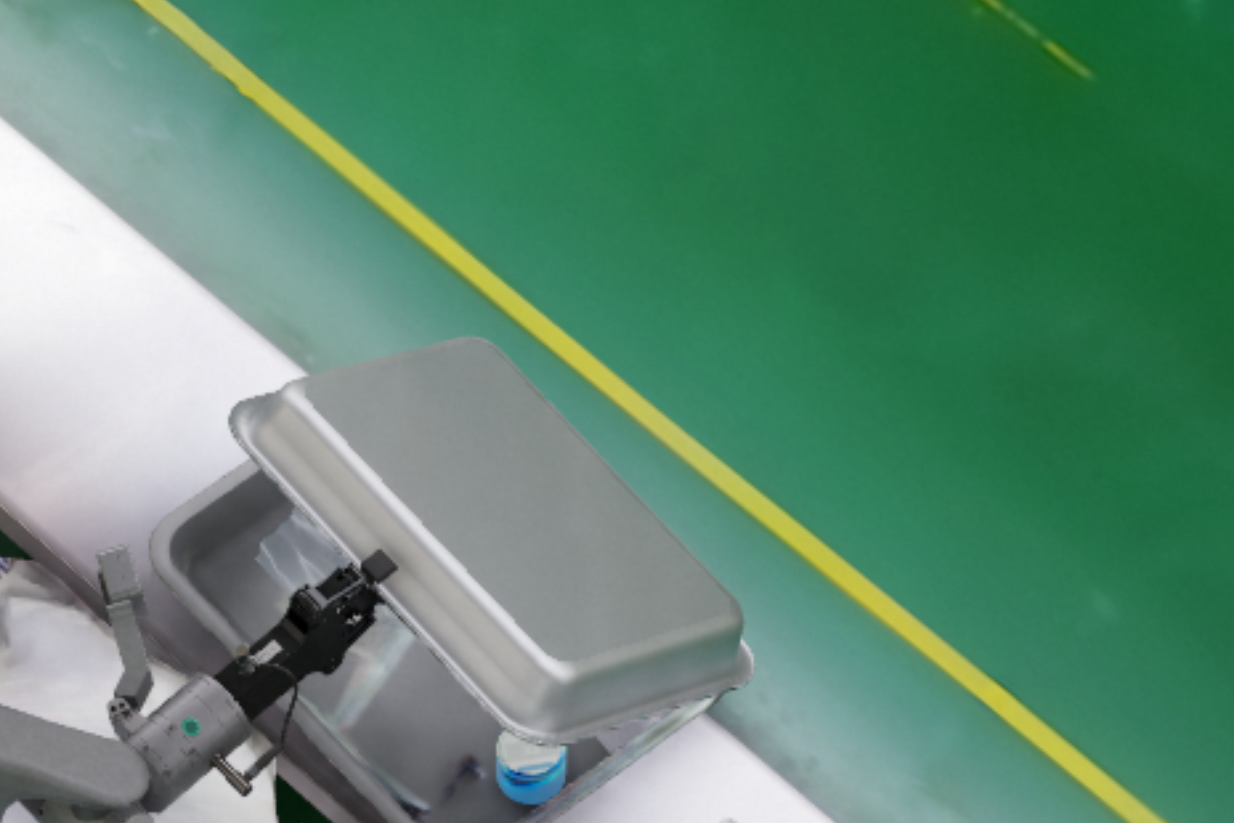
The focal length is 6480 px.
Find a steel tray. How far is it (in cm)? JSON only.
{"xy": [457, 519], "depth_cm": 451.5}
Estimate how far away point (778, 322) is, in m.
4.856
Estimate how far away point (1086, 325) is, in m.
4.861
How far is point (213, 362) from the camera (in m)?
4.791
